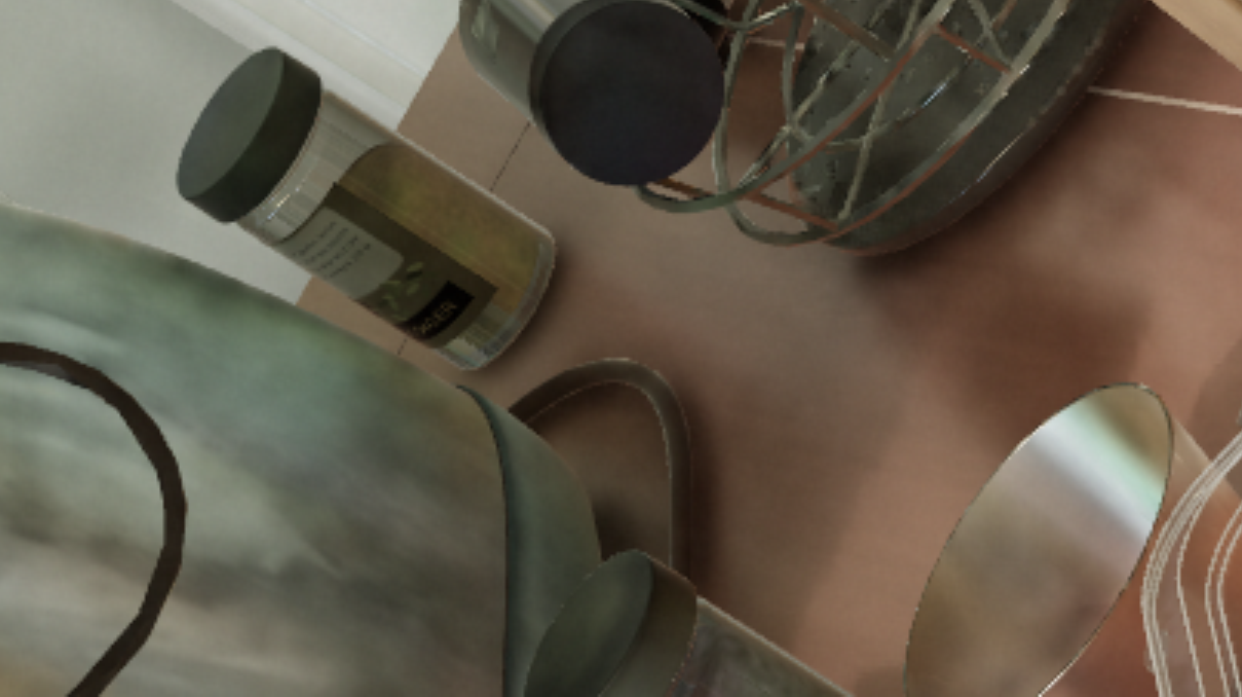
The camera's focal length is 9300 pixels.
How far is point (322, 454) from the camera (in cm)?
210.2
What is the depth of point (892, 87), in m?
2.129
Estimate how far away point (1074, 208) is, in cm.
206.6
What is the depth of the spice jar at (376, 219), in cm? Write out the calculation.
True size ≈ 9.4 cm
Edges: (206, 106), (527, 320)
Size in the image = sqrt((527 - 206)^2 + (320 - 106)^2) = 386 px
Distance from the camera = focal length * true size / size in the image = 9300 * 9.4 / 386 = 226.5 cm
